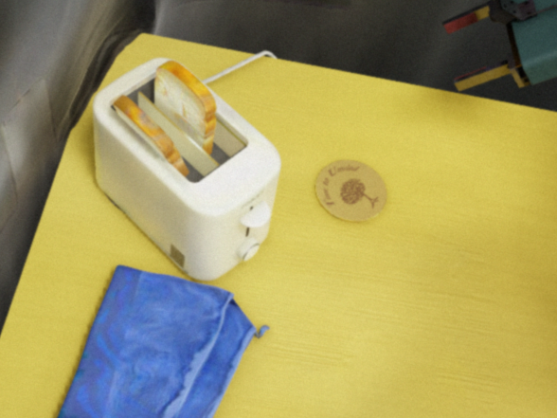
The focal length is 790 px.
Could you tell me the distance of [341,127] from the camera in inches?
44.06

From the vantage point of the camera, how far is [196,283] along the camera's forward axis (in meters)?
0.93

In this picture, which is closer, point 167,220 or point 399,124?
point 167,220

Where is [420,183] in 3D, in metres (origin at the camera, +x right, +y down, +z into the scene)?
(0.194, -0.035, 1.087)

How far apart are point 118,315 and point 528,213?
568 mm

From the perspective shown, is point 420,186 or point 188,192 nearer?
point 188,192

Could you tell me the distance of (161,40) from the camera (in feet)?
3.80

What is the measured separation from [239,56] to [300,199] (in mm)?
258

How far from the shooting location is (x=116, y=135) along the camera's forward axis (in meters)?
0.86

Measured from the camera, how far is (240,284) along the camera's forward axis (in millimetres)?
967

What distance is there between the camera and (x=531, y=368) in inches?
37.97

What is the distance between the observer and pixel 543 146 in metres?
1.15

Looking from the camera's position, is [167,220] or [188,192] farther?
[167,220]

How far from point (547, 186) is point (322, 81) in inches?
13.80

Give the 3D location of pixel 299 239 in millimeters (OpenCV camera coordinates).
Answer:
(27, 39, 1013)

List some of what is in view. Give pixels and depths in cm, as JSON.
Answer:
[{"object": "brown bread slice", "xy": [170, 154], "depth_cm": 83.8}, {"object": "brown coaster", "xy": [350, 190], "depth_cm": 105.9}, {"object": "white power cord", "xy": [208, 79], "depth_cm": 109.8}, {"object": "blue towel", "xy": [157, 336], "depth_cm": 88.5}]

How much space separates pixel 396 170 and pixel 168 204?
367mm

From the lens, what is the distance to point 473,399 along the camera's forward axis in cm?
93.2
